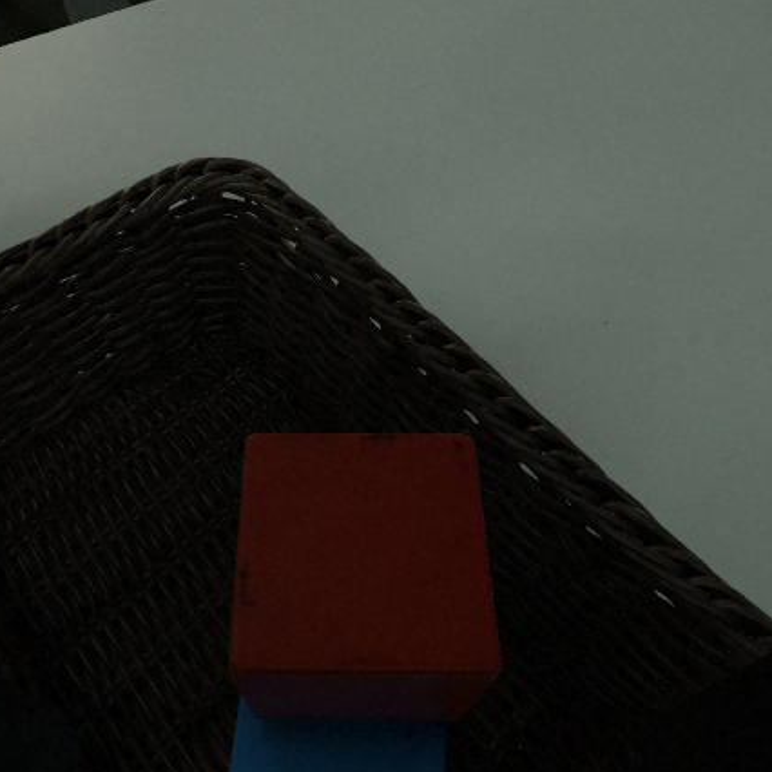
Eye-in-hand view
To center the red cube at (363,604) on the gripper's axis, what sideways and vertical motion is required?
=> 0.3 centimeters right, 0.7 centimeters up.
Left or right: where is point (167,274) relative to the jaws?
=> Left.
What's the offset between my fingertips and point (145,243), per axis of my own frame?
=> 7.2 centimeters left, 9.2 centimeters up, 18.6 centimeters forward.
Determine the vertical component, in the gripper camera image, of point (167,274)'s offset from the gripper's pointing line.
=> 8.1 centimeters up.
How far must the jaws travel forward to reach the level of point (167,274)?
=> 19.4 centimeters.
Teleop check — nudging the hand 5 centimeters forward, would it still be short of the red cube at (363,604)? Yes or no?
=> No.
